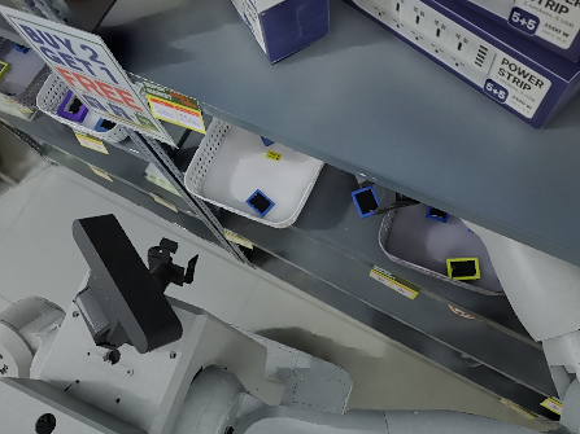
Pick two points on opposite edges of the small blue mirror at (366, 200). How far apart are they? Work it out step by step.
Actual size ≈ 5.3 cm
Opposite edges: (361, 189), (372, 214)
Size in pixels = √((372 - 361)² + (214 - 189)²) = 27 px
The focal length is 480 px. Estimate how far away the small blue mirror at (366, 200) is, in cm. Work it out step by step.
Distance = focal length · actual size / size in pixels = 480 · 5.3 / 27 = 94.2 cm
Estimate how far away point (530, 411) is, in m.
1.48
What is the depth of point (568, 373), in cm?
63.0
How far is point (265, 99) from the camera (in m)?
0.67
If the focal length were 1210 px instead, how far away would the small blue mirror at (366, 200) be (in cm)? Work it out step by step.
Distance = focal length · actual size / size in pixels = 1210 · 5.3 / 27 = 237.5 cm
